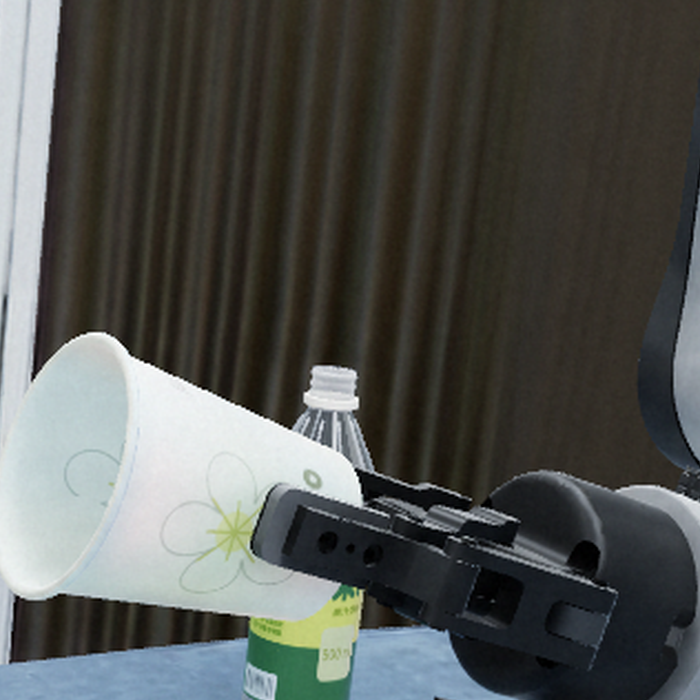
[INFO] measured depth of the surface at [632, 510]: 0.6 meters
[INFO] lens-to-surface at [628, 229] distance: 1.6 meters
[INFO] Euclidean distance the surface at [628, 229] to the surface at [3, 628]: 0.6 meters
